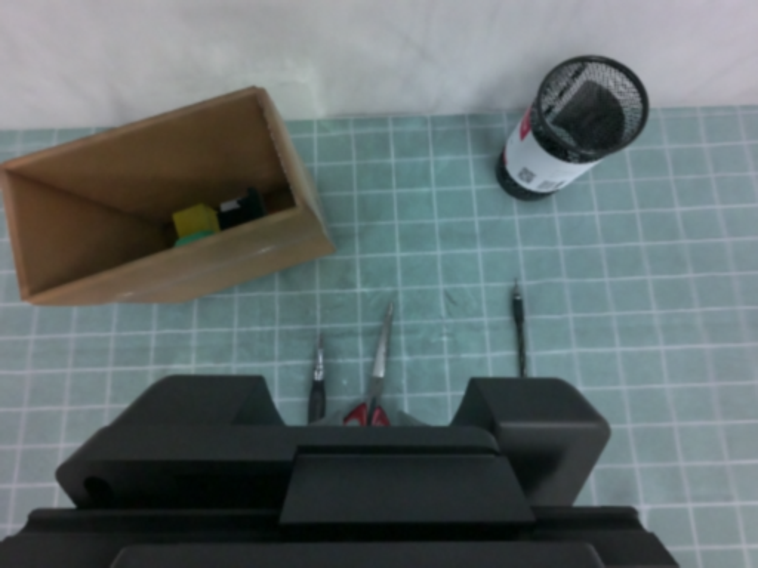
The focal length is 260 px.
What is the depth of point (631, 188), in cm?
30.5
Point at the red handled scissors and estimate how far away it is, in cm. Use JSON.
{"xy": [361, 413], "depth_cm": 27.1}
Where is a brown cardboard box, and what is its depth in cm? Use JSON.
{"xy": [82, 207], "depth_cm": 22.1}
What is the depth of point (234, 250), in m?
0.192
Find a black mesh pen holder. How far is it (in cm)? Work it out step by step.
Position in the image: (545, 172)
Endpoints: (540, 85), (591, 166)
Span in the image = √((591 - 540)² + (166 - 85)²) = 96 px
Physical span ≈ 8.3 cm
Depth = focal length · physical span / span in the image = 260 · 8.3 / 96 = 22.5 cm
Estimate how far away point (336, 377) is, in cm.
28.5
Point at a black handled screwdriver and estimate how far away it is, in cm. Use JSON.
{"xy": [316, 389], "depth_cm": 26.8}
